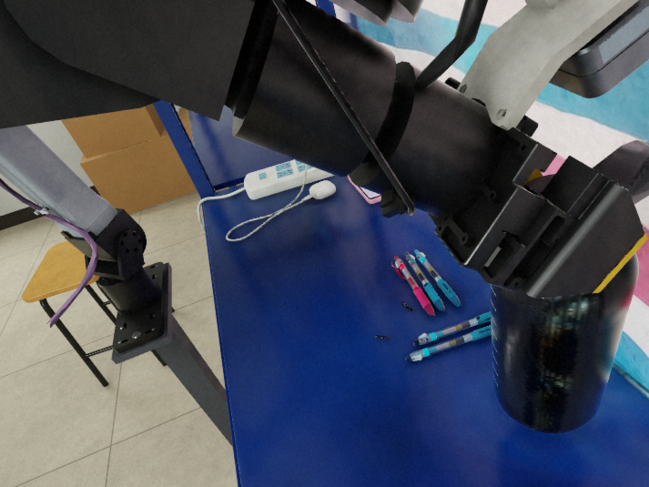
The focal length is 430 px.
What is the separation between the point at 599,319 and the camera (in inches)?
9.23

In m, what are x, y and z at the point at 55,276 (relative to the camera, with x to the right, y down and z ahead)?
(-0.859, 0.116, 1.517)

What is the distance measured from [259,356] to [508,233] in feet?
1.47

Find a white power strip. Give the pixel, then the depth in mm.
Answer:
[273,185], 956 mm

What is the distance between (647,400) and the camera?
373 millimetres

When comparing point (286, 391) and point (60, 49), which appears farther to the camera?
point (286, 391)

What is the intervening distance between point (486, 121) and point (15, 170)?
568 mm

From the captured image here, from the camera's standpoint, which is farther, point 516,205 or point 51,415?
point 51,415

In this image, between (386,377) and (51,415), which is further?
(51,415)

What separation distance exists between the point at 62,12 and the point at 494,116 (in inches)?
6.06

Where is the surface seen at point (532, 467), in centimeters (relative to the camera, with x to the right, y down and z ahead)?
(19.0, 20.5, 35.7)

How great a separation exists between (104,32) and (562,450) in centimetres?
43.9

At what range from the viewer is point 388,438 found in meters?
0.42

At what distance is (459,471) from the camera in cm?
37.4

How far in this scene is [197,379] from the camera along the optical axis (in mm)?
806

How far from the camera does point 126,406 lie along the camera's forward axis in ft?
5.14

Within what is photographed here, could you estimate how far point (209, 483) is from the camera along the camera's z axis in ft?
4.01

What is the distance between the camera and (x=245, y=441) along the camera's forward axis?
1.547 feet
